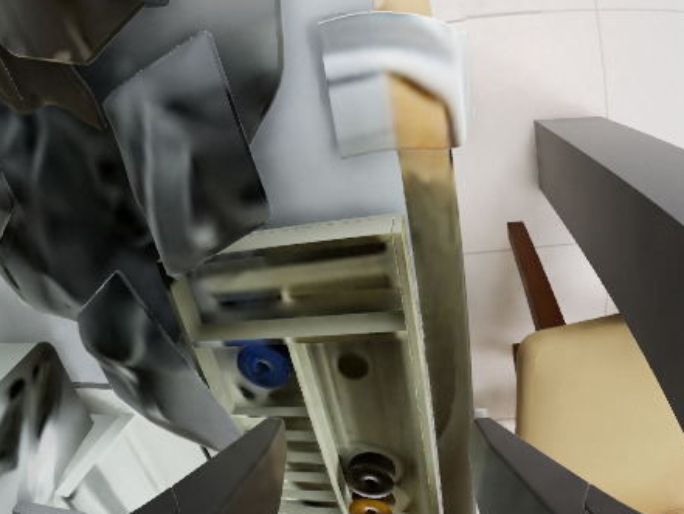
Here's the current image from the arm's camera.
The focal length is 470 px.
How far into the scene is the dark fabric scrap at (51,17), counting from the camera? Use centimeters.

Depth: 10.2 cm.

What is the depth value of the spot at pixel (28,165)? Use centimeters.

13.6 cm from the camera.

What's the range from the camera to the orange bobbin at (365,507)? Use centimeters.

The camera is 19.0 cm from the orange bobbin at (365,507).

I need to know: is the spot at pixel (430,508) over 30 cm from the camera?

No.

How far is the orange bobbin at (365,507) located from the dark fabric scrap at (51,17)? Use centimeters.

I get 22.1 cm.

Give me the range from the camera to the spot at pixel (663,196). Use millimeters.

Somewhere near 319 mm.

